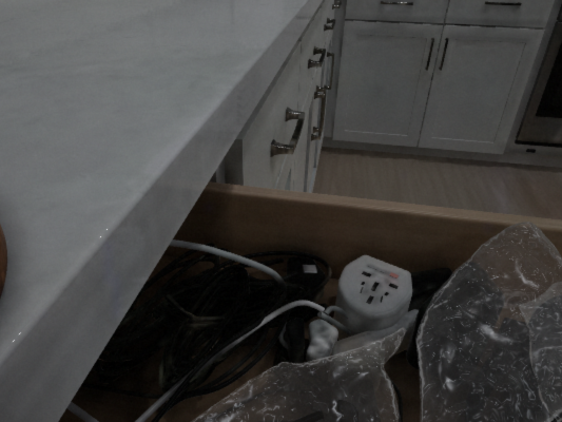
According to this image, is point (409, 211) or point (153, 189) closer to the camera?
point (153, 189)

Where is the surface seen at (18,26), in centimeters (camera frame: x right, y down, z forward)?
(-26.9, -18.9, 43.3)

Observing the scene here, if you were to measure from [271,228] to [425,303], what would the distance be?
147 millimetres

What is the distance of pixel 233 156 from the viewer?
0.41 meters

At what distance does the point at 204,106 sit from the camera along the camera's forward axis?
0.24m

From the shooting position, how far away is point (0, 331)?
0.10m

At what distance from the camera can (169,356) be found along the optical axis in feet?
0.90

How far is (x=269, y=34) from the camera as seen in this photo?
1.392ft

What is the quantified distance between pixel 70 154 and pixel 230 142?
117mm

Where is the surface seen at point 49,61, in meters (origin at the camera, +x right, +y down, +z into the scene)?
(-0.175, -0.112, 0.319)

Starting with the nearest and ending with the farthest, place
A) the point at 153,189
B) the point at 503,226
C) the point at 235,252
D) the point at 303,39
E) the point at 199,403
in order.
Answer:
1. the point at 153,189
2. the point at 199,403
3. the point at 503,226
4. the point at 235,252
5. the point at 303,39

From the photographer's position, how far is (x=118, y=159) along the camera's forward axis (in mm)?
183

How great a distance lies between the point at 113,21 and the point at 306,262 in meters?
0.34

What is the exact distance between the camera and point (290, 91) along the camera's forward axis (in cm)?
70.6

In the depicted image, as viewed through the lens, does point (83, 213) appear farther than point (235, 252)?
No

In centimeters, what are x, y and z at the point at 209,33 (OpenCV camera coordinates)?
(-7.1, -17.5, 42.3)

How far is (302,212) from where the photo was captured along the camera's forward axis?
14.88 inches

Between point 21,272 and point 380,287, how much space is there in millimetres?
263

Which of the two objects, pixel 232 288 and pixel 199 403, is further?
pixel 232 288

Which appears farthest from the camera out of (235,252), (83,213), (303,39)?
(303,39)

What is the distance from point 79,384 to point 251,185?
1.124 ft

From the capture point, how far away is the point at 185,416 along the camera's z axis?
0.29 meters

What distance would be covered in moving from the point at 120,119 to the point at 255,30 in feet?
0.87
